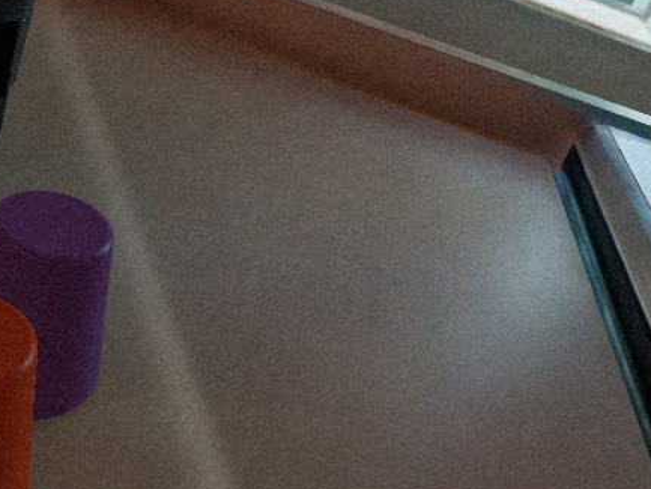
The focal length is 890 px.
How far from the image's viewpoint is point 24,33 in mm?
302

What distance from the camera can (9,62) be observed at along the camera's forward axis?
11.70 inches

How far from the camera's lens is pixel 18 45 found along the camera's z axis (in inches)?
11.73

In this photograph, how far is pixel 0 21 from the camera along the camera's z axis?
281 millimetres
